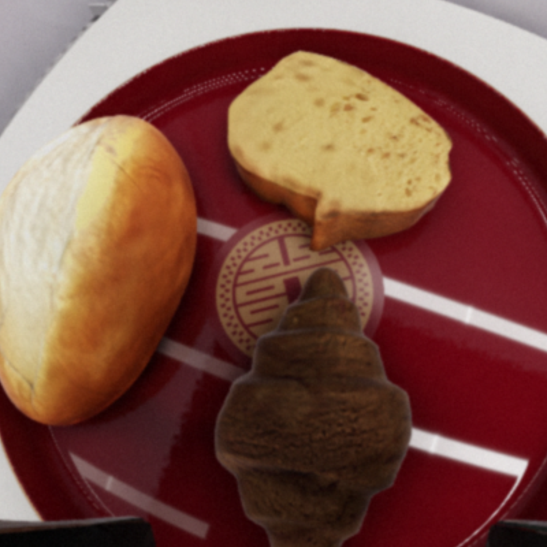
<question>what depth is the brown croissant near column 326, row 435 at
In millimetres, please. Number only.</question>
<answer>115</answer>
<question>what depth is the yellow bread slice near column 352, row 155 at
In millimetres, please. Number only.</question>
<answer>178</answer>
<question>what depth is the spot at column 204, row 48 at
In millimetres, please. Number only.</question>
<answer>216</answer>
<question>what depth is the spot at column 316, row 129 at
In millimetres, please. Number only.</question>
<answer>185</answer>
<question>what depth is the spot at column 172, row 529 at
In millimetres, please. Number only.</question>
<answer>152</answer>
